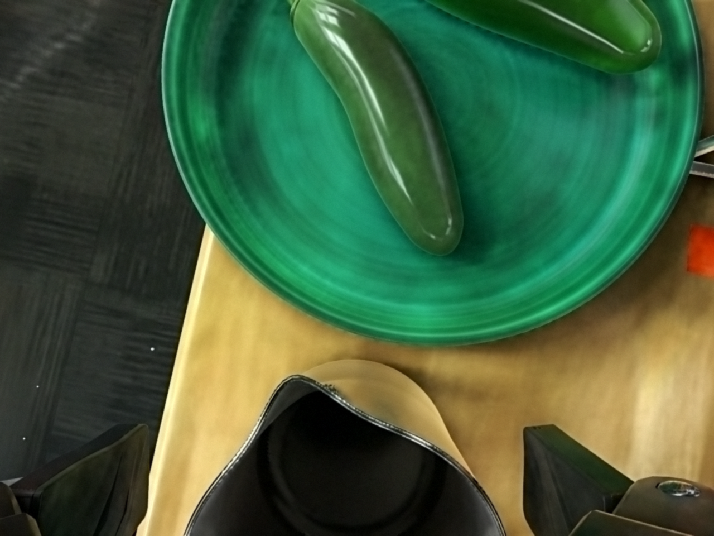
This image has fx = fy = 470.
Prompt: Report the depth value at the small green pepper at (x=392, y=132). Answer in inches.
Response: 6.0 inches

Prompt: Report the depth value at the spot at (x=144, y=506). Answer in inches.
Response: 4.2 inches

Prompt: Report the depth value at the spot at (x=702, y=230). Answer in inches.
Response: 7.2 inches

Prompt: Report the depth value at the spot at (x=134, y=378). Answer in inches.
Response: 36.6 inches

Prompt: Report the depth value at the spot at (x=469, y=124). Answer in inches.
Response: 7.1 inches

